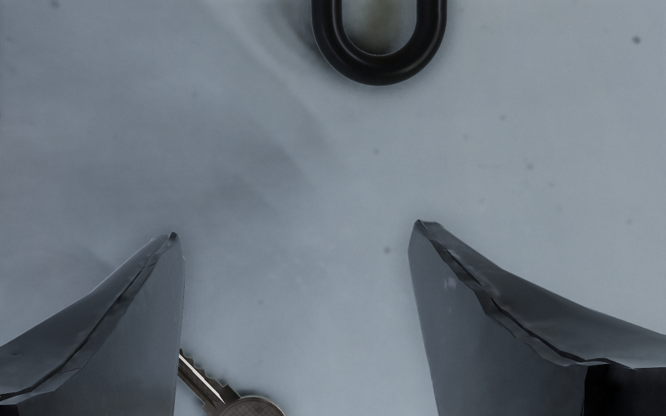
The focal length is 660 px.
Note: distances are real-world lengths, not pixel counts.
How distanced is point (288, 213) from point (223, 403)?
0.053 metres

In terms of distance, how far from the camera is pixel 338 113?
17.4 cm

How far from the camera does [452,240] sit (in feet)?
0.421

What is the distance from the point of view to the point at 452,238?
5.11 inches

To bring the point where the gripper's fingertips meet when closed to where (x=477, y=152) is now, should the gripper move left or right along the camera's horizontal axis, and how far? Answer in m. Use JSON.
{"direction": "right", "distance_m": 0.048}

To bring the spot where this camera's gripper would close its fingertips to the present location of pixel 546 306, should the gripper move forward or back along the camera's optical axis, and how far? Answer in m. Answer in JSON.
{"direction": "back", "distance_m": 0.050}

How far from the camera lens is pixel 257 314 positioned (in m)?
0.176

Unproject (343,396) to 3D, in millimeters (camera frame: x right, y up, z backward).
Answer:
(3, -52, -180)

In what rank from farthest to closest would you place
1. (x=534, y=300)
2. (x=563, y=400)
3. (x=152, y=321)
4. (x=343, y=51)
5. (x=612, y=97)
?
(x=612, y=97), (x=343, y=51), (x=152, y=321), (x=534, y=300), (x=563, y=400)

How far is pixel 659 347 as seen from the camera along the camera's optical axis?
7.0cm

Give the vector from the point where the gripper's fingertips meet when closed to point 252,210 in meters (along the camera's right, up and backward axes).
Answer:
(-0.013, 0.002, -0.032)

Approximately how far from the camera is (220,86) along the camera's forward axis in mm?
170

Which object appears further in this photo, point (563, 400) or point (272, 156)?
point (272, 156)

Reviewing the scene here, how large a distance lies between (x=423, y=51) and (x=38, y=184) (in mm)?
103

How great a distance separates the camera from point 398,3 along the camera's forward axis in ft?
0.566

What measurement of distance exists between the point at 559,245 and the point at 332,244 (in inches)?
2.48

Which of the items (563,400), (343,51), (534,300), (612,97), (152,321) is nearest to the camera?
(563,400)

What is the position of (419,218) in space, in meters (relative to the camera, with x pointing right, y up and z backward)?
(0.023, -0.003, -0.178)

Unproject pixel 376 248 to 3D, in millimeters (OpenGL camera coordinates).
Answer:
(12, -11, -178)

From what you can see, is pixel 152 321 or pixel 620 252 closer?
pixel 152 321

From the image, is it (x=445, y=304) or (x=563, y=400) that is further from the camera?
(x=445, y=304)

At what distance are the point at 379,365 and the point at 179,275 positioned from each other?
66mm

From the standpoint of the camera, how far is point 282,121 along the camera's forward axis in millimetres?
172

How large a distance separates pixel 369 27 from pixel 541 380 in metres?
0.119

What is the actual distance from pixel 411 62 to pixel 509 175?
0.142 ft

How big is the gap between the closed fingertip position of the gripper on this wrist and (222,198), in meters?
0.037

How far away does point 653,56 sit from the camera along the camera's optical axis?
0.180m
